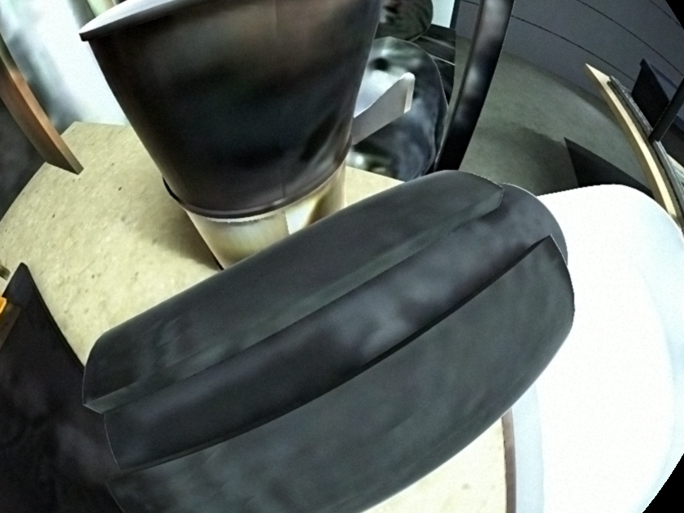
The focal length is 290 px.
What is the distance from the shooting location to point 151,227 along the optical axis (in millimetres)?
168

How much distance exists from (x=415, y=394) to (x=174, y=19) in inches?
3.38

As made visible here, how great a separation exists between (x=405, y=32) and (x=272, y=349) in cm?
67.0

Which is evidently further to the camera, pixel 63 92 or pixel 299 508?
pixel 63 92

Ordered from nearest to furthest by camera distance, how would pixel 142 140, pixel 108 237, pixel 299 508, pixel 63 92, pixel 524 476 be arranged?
pixel 299 508
pixel 142 140
pixel 524 476
pixel 108 237
pixel 63 92

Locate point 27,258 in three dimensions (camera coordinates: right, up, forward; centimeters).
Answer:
(-27.1, -0.7, 14.8)

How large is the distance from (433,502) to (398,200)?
0.448 feet

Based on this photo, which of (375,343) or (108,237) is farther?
(108,237)

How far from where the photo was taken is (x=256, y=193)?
0.282ft

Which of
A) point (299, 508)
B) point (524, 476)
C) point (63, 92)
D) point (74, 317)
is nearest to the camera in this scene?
point (299, 508)

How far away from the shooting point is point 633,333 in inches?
5.33

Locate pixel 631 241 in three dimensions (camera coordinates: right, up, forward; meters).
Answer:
(0.231, 0.008, 0.153)

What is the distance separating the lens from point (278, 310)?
6.2 centimetres

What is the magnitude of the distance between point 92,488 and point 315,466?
14.8 centimetres

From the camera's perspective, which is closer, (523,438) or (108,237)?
(523,438)

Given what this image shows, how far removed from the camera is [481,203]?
8.3cm

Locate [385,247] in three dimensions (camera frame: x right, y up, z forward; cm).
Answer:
(1.0, 0.2, 7.0)

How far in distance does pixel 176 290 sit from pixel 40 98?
40.8cm

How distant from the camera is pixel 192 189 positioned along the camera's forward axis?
0.269ft

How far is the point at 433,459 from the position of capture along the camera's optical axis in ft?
0.187

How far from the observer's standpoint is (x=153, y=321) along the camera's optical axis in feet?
0.218

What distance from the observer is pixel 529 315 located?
0.212 feet

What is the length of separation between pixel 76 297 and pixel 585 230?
0.364 meters
